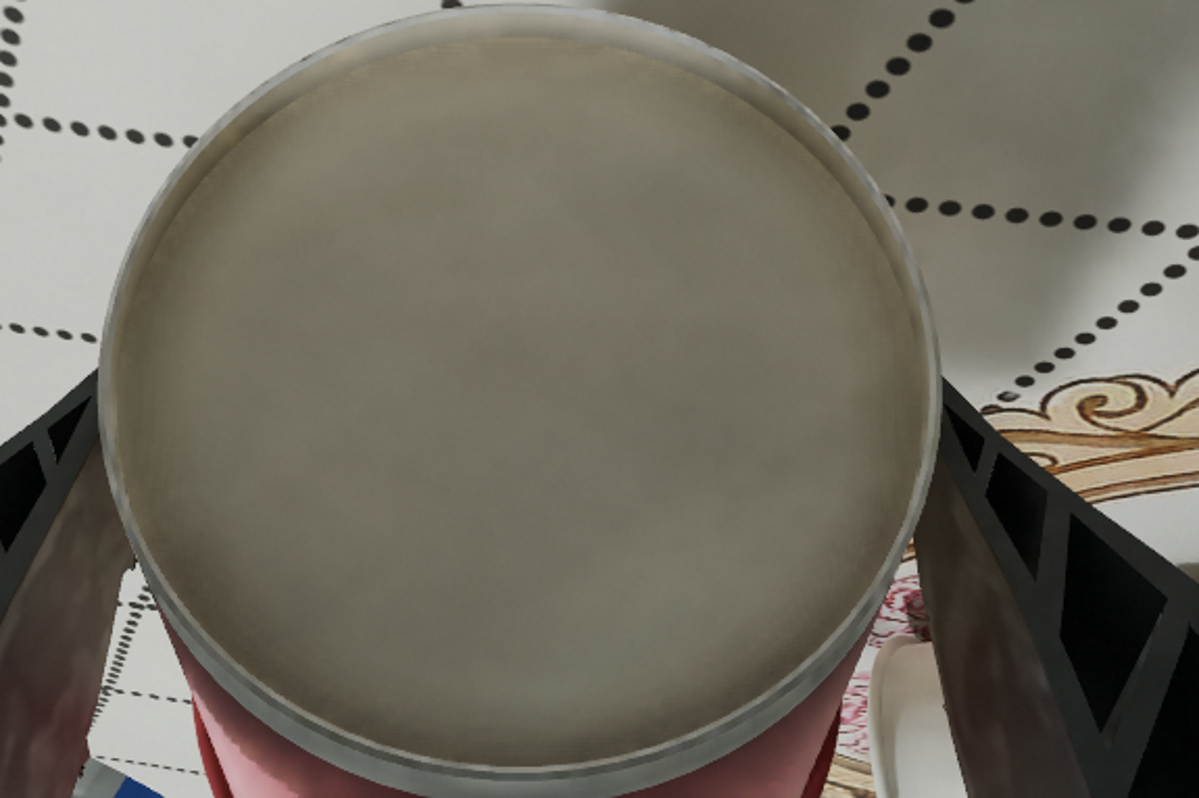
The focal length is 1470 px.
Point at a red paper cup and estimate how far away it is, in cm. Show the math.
Location: (413, 546)
Opposite edges: (98, 400), (941, 400)
Apparent span = 941 - 98 = 843 px
Actual span ~ 6.4 cm
Depth = focal length * actual span / apparent span = 1470 * 6.4 / 843 = 11.2 cm
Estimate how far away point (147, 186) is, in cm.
24.3
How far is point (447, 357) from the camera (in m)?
0.11
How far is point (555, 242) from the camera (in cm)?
11.7
